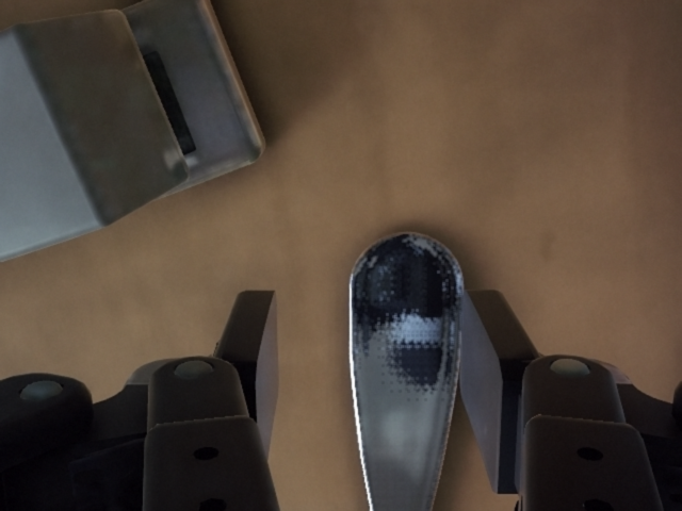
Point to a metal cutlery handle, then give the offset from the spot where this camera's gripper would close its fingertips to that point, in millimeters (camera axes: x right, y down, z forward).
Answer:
(404, 422), offset (9, 23, 32)

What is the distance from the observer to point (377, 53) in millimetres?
169

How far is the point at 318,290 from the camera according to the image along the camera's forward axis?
0.18 m

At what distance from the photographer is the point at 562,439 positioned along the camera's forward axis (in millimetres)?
78

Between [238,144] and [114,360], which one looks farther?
[114,360]

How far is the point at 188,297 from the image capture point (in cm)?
18.4

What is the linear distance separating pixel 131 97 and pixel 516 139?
0.284 ft

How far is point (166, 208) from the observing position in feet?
0.59

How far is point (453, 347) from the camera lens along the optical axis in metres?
0.18

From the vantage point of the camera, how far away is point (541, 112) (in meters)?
0.17

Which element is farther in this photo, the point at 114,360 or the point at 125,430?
the point at 114,360

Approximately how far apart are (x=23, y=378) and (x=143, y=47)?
0.258ft

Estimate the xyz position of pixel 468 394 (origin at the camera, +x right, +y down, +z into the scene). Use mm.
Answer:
(23, 25, 144)

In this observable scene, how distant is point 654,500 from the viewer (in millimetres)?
69

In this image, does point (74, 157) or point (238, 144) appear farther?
point (238, 144)

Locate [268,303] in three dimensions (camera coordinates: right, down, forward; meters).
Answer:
(-0.013, 0.009, 0.138)

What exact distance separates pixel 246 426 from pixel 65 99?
58mm
